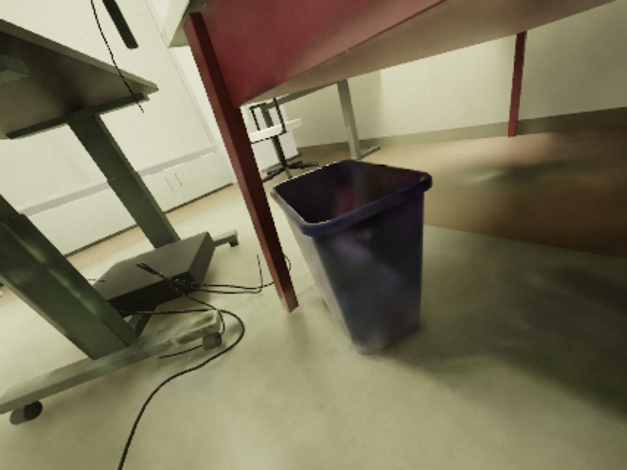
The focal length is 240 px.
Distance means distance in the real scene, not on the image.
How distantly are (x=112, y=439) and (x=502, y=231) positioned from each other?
124.6 centimetres

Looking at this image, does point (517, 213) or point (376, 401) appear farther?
point (517, 213)

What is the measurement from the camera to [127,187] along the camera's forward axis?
1.040 meters

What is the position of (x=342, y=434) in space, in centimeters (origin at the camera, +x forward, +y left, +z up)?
(44.6, -5.6, -37.4)

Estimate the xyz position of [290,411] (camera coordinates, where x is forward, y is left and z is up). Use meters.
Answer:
(0.508, 0.049, -0.376)

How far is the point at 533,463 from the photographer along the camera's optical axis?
34.4 cm

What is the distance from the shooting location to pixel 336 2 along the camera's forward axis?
0.731 feet

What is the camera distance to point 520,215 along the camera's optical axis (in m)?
0.846

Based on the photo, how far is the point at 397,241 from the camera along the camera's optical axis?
42.8 centimetres

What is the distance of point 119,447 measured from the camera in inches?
21.77

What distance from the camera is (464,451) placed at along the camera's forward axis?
1.236ft

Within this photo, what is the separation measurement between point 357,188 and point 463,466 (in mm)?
588

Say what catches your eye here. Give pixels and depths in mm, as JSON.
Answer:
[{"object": "blue bin", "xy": [364, 237], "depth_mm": 397}]

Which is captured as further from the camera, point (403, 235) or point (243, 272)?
point (243, 272)

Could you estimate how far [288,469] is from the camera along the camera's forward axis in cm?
42.6

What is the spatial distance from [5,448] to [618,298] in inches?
60.23

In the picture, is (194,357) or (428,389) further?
(194,357)

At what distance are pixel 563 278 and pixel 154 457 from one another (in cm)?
103.1
